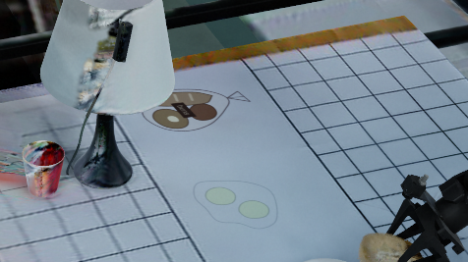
How long is the cup at (39, 173), as best you can tell (cm)? Roughly is fine. Don't use digits.
Nine centimetres.

How much is the width of the cup at (39, 173) (cm)? Roughly is fine. Don't use digits.
Six centimetres.

If you measured straight from the cup at (39, 173) to the table lamp at (134, 35) with a ruler, what would you get (cm)? Roughly is fine. Don't use digits.
Thirty centimetres.

